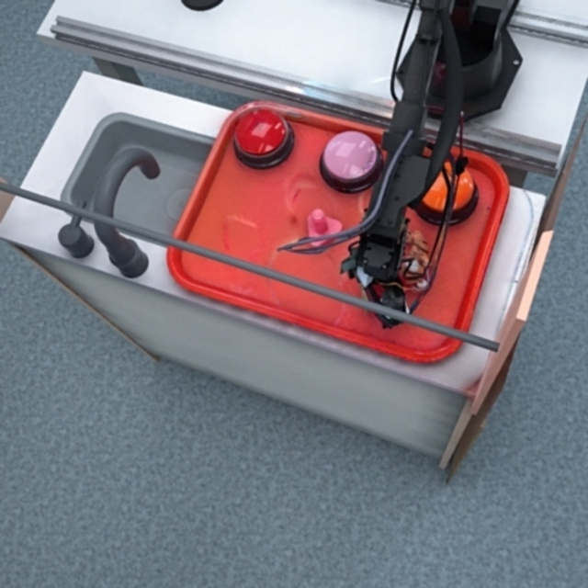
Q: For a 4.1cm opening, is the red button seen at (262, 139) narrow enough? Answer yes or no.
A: no
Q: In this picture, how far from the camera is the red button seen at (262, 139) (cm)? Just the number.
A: 100.2
